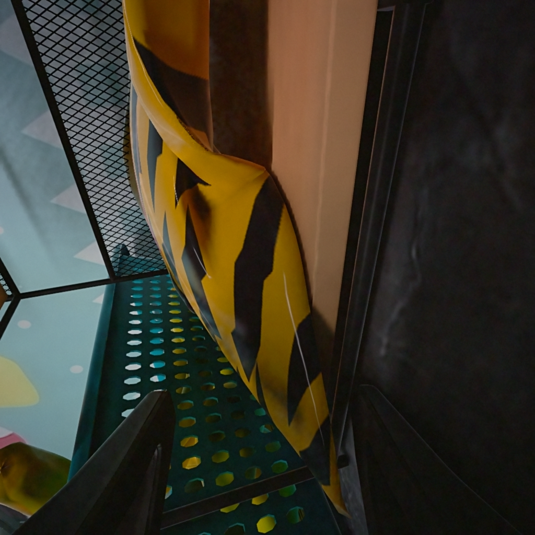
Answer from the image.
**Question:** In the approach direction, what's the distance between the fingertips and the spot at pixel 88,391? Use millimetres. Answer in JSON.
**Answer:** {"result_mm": 47}

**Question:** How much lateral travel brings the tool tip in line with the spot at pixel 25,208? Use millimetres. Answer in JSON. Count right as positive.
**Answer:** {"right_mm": -211}

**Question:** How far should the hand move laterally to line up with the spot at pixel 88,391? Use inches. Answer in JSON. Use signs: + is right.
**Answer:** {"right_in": -3.4}

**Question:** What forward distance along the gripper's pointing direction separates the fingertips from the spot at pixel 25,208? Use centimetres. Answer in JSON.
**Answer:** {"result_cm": 22.2}

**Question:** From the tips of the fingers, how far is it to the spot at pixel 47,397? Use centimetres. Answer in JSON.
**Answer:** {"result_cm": 44.9}

